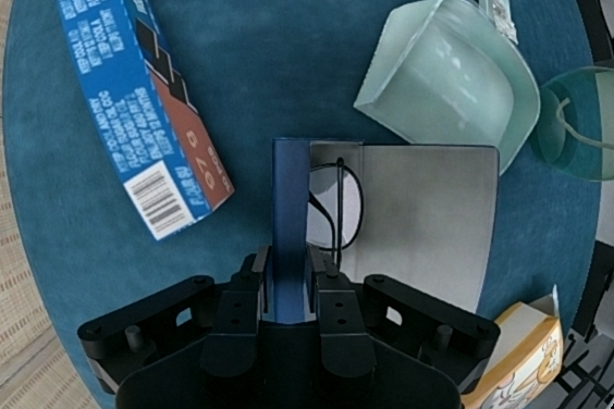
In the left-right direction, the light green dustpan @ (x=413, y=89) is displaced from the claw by 93 mm right.
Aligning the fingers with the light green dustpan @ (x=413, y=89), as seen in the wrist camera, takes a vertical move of 110 mm up.
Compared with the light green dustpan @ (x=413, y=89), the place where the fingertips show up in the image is lower.
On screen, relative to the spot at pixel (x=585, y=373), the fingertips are higher.
